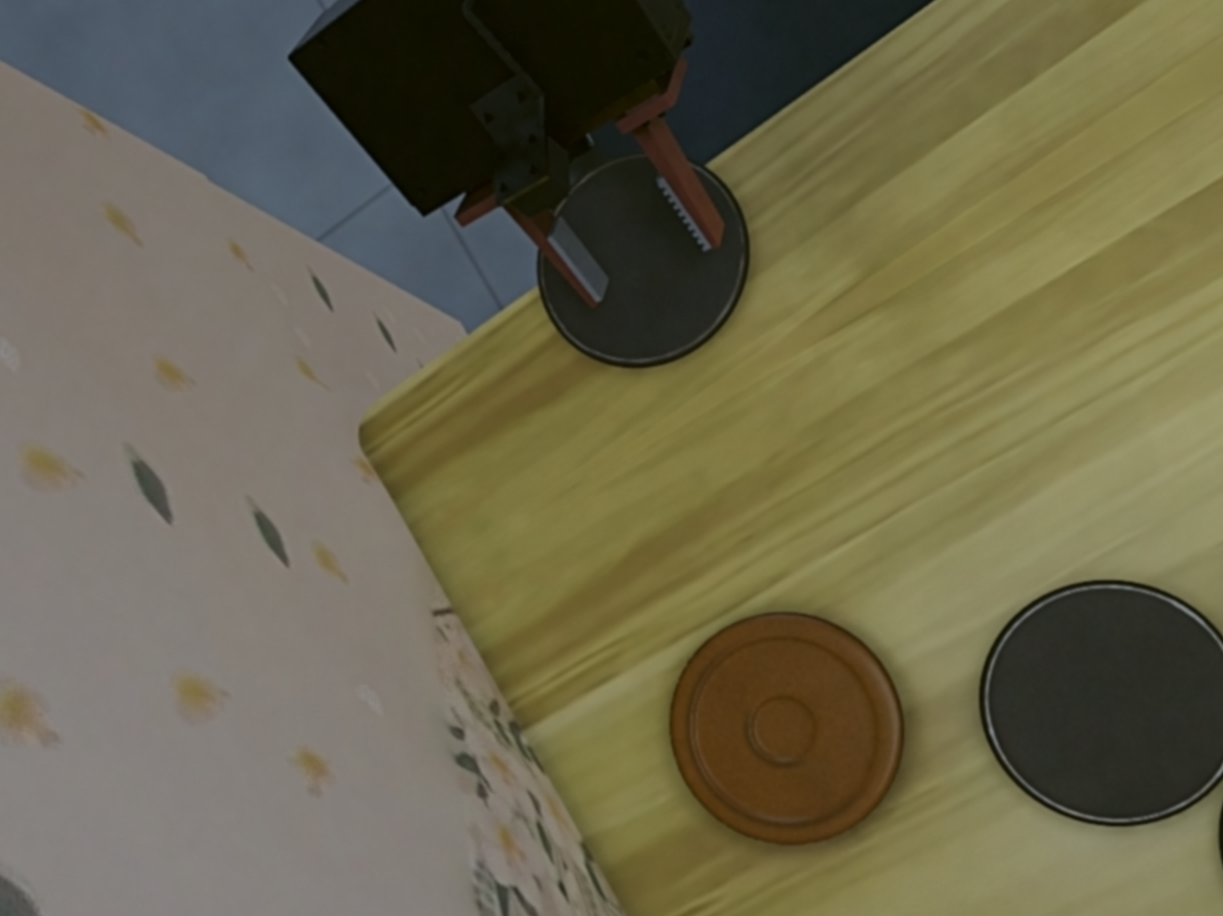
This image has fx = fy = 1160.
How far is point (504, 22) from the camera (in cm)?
45.1
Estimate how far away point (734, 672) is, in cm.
56.4
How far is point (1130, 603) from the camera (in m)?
0.52
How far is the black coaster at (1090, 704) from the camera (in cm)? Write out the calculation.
Actual span ≈ 11.1 cm
Opposite edges: (1113, 580), (1113, 826)
Apparent span = 826 - 580 = 246 px
Distance from the camera = focal length · actual span / apparent span = 1160 · 11.1 / 246 = 52.3 cm
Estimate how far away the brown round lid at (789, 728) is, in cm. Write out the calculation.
Actual span ≈ 11.1 cm
Opposite edges: (669, 728), (904, 728)
Apparent span = 904 - 669 = 235 px
Distance from the camera = focal length · actual span / apparent span = 1160 · 11.1 / 235 = 54.8 cm
